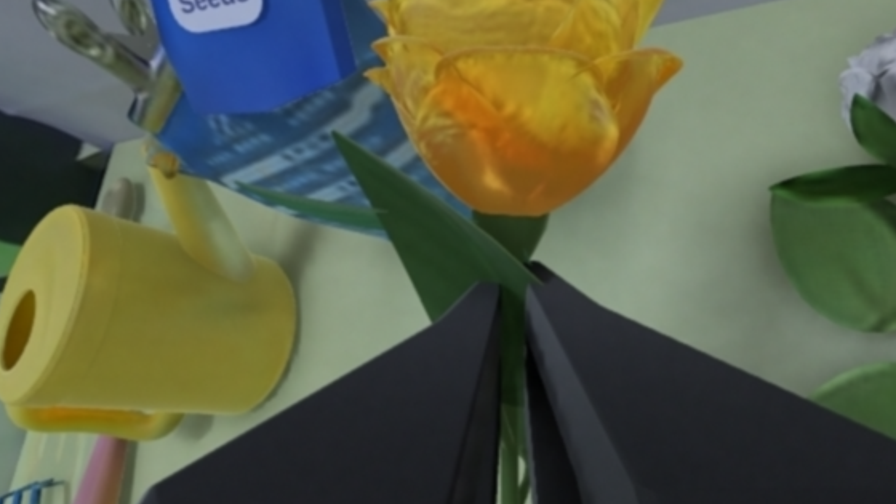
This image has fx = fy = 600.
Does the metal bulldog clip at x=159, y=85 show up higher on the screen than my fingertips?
Yes.

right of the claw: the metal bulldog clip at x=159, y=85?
no

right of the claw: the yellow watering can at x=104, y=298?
no

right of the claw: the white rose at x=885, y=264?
yes

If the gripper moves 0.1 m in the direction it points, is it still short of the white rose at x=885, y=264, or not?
no

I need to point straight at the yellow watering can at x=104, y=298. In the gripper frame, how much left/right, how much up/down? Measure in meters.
To line the gripper up with the yellow watering can at x=104, y=298 in its own frame, it should move 0.176 m left and 0.087 m down.

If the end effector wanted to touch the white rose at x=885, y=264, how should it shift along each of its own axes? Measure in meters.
Move the gripper 0.114 m right, 0.031 m down and 0.063 m forward.

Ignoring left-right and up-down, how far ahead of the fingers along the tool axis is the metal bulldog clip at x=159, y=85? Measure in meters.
About 0.099 m along the axis.

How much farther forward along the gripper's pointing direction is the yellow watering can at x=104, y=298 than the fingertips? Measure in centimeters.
12.7 cm or so.

